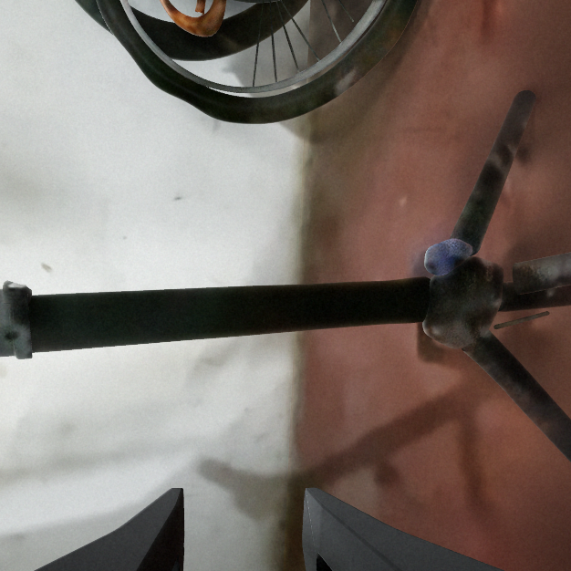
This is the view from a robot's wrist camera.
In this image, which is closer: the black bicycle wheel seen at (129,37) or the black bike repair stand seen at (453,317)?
the black bike repair stand
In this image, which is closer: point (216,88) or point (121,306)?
point (121,306)
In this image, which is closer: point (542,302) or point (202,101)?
point (542,302)
